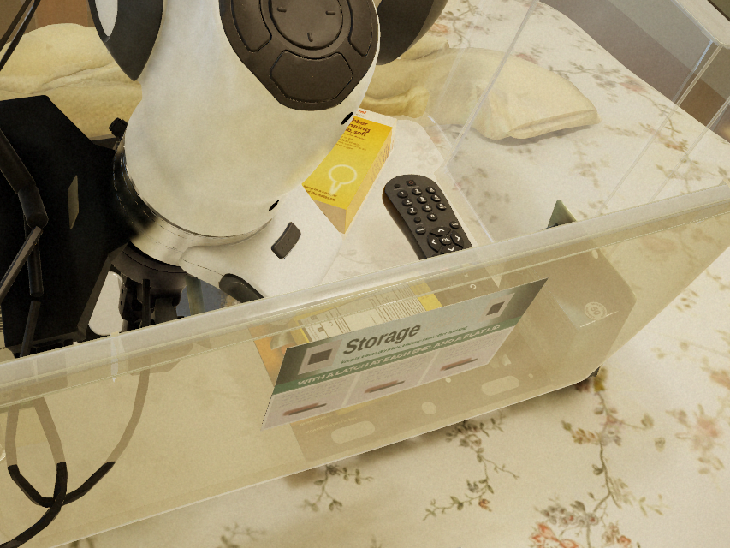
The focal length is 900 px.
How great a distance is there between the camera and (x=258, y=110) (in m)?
0.350

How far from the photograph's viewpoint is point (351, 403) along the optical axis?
519 mm

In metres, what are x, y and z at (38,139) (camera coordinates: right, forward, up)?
(-0.170, 0.466, 0.070)

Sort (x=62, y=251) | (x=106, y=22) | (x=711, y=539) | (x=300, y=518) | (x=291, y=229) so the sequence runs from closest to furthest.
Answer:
1. (x=106, y=22)
2. (x=62, y=251)
3. (x=291, y=229)
4. (x=300, y=518)
5. (x=711, y=539)

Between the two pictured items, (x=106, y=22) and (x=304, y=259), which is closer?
(x=106, y=22)

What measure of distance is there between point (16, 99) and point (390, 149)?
1.372 ft

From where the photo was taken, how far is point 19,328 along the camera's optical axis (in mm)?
437

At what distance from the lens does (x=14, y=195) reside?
17.95 inches

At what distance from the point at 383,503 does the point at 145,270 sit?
23.4cm

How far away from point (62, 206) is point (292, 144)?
155 mm

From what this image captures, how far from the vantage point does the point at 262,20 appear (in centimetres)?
34.1

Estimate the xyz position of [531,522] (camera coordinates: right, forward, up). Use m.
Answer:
(0.113, 0.622, -0.169)

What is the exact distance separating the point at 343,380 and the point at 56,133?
0.657ft

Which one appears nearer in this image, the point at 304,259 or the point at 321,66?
the point at 321,66

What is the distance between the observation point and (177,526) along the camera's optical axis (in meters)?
0.581

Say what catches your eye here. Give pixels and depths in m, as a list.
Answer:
- black remote (435, 232): 0.715 m

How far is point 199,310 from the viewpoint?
491mm

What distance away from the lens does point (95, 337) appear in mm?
636
